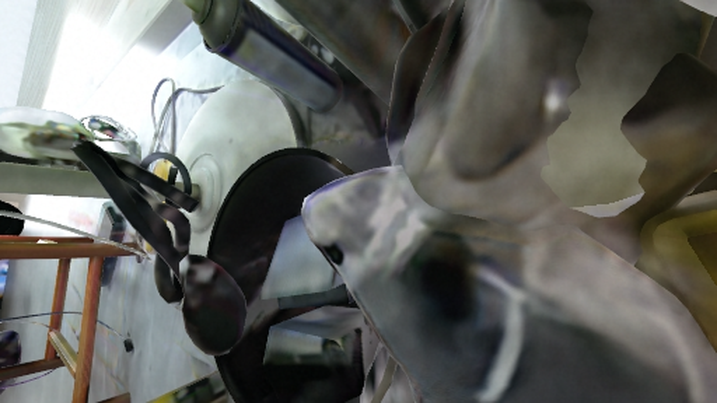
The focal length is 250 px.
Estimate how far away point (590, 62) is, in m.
0.095
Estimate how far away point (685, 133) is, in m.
0.091
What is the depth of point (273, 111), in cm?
39.6
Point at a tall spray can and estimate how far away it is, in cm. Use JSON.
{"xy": [293, 69], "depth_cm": 29.1}
